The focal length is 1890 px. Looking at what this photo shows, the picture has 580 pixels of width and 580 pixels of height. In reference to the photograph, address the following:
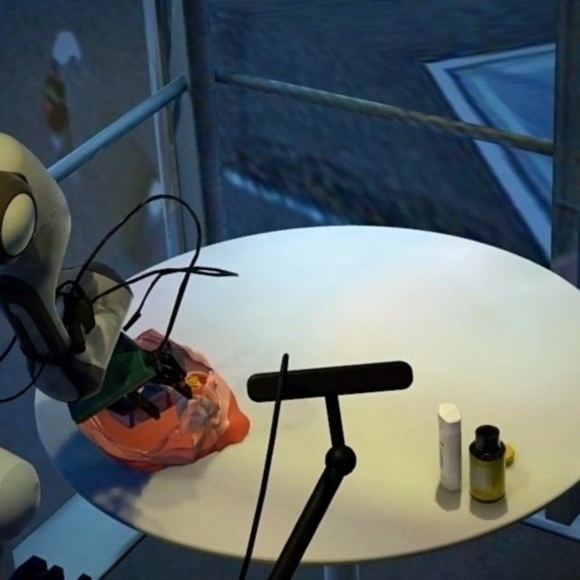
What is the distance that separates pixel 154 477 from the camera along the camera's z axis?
268.5 cm

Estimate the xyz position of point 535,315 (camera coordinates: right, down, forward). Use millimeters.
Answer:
(388, 41, 2993)

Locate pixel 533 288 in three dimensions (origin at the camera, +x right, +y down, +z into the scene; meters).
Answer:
(0.395, -0.002, 3.064)

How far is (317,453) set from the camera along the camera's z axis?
8.896ft

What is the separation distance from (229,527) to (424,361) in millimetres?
484

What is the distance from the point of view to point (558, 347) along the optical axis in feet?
9.55

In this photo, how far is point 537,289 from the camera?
306.1 cm

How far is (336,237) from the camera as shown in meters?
3.24

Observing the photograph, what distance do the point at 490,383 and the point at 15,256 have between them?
0.98 m

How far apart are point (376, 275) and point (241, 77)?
1.12 meters

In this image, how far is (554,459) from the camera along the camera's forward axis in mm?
2669

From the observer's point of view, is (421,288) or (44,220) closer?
(44,220)

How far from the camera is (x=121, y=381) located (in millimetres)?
2514

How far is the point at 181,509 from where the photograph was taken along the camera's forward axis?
2617 millimetres

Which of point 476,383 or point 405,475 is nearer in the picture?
point 405,475

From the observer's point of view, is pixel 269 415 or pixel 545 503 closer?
pixel 545 503

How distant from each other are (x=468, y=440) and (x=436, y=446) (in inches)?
1.91
